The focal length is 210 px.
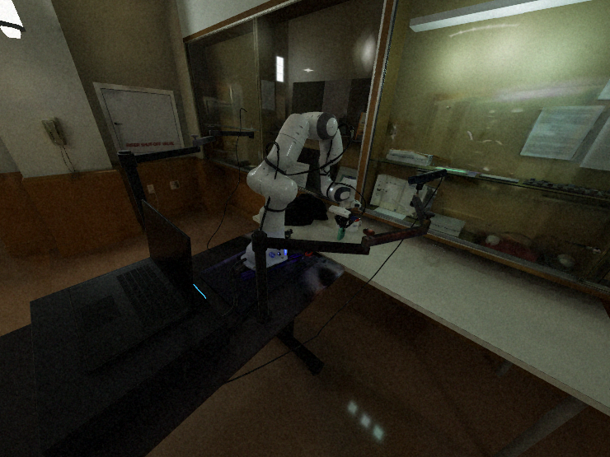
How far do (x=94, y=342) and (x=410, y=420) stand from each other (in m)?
1.51

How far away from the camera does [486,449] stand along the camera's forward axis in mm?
1092

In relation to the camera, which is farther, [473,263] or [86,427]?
[473,263]

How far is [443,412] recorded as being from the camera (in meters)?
1.22

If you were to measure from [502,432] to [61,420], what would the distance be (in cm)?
186.1

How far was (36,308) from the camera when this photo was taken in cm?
61.9

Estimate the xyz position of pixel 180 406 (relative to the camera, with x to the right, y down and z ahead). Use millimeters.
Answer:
(-302, 430, 521)

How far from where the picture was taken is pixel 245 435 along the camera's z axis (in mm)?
1105

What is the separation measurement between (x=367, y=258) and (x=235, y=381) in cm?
110.6

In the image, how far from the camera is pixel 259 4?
61.13 inches

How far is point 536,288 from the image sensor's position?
3.444 feet

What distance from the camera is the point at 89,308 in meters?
0.61

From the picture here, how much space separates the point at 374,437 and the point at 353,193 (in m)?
1.30

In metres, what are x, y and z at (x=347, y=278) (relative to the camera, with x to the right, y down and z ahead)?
(0.444, 0.514, 2.188)

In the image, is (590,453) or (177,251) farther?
(590,453)

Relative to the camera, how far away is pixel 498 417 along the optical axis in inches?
47.71
